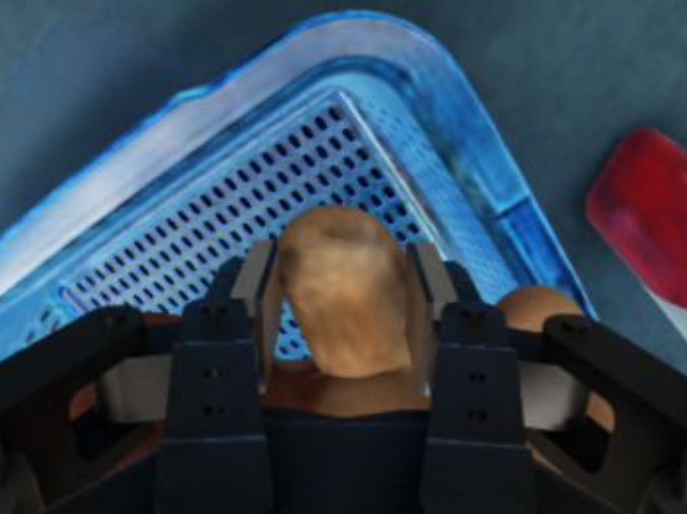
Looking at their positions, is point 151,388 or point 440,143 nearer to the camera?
point 151,388

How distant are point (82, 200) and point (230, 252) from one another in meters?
0.129

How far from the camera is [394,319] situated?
5.96 inches

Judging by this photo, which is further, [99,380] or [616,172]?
[616,172]

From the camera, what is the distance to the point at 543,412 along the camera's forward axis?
0.366ft

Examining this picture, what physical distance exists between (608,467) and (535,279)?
0.415 feet

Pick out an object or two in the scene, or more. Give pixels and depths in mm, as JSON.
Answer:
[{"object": "red white juice bottle", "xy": [680, 244], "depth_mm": 239}, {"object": "blue basket", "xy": [341, 72], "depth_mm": 182}]

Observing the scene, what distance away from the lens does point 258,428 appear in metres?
0.075

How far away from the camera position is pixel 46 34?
0.261 meters

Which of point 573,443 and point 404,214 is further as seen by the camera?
point 404,214

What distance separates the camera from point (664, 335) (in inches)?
14.71

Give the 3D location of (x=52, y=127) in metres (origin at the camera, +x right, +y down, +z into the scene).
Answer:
(-0.142, -0.061, 0.283)

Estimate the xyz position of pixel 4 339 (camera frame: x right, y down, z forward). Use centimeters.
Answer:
(-16.7, 4.4, 28.4)

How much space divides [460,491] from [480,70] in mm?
254

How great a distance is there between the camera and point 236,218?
309 millimetres

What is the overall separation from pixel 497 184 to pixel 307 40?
75mm

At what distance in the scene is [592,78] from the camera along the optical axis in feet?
0.946

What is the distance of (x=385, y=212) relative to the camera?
312mm
